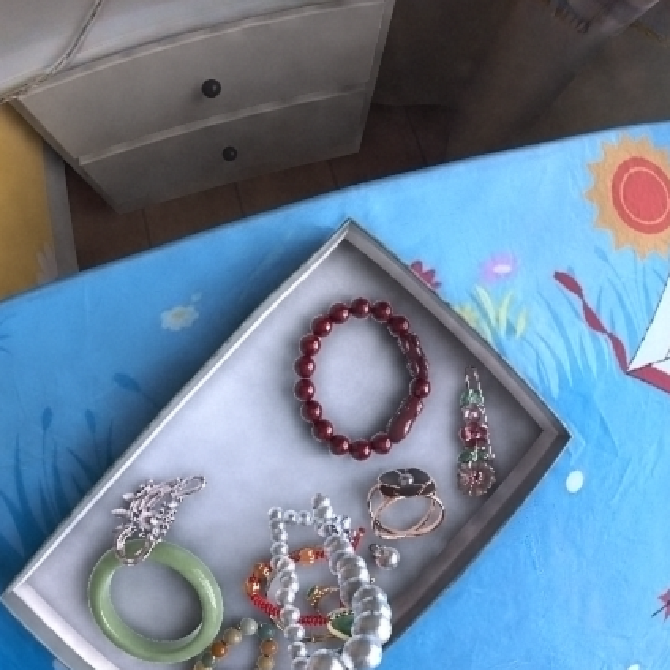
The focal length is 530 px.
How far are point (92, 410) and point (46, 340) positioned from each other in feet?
0.169

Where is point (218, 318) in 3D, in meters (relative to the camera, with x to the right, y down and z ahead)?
(-0.066, -0.009, 0.293)

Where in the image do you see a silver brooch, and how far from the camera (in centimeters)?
(146,495), 27.1 centimeters

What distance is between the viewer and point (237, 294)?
0.968 ft

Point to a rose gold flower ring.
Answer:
(391, 479)

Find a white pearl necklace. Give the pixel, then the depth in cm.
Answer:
(361, 647), 8.8 cm

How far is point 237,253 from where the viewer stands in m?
0.295

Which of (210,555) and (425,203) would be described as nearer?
(210,555)

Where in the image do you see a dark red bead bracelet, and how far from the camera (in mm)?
[395,327], 286 mm

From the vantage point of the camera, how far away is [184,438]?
0.284m

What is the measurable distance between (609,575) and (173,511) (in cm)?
28.8

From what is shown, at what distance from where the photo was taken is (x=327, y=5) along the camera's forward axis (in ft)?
1.722

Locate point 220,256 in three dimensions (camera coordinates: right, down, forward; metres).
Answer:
(-0.066, -0.045, 0.294)

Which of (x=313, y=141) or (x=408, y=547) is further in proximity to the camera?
(x=313, y=141)

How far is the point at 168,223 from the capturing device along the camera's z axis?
3.163ft

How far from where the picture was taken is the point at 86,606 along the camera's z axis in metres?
0.270

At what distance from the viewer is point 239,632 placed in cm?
26.6

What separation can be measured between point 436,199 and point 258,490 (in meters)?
0.201

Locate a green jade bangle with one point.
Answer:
(103, 574)

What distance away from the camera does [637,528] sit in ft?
1.003

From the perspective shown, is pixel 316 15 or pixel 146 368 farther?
pixel 316 15

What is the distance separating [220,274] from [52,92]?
1.372 ft
